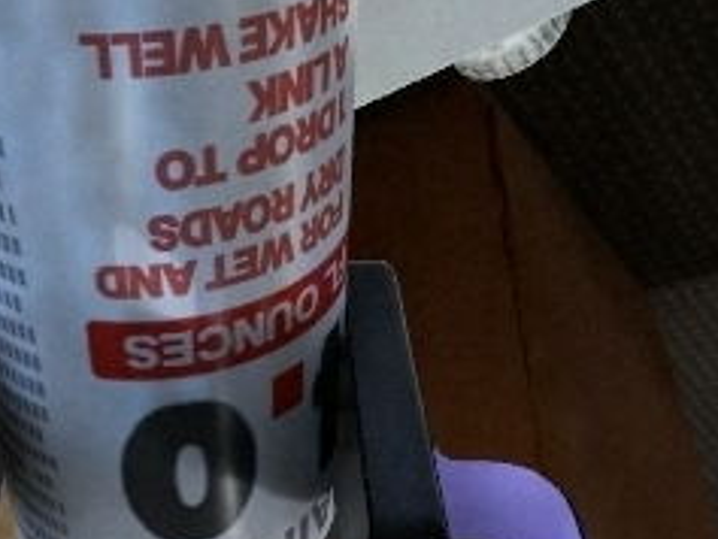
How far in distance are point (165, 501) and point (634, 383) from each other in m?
1.247

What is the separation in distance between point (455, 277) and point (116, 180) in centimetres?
99.5

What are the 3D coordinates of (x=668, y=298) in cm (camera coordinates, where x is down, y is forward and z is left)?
(4.3, 158.8, -46.8)

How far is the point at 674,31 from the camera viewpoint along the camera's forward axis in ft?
3.861

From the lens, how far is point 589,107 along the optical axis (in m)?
1.276

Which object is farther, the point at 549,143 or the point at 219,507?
the point at 549,143

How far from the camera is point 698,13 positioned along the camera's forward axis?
3.791ft

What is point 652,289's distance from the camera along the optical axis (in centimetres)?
157.1

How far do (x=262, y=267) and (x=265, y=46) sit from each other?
20mm

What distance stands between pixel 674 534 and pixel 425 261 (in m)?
0.411

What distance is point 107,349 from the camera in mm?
84

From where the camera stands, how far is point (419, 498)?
0.282 feet

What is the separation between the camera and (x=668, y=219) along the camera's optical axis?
1440mm

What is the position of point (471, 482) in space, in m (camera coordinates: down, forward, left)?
(0.019, 0.092, -0.010)

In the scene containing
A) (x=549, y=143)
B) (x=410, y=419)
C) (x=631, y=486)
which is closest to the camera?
(x=410, y=419)

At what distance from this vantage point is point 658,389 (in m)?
1.386

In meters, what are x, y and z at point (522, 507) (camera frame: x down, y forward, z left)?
(0.021, 0.090, -0.014)

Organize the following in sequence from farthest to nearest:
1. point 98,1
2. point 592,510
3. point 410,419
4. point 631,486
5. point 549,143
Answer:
point 549,143 → point 631,486 → point 592,510 → point 410,419 → point 98,1

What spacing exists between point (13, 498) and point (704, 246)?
147.6 centimetres

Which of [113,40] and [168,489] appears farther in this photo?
[168,489]

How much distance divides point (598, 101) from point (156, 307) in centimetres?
124.4

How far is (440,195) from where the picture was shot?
45.12 inches

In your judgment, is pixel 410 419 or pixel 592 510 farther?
pixel 592 510
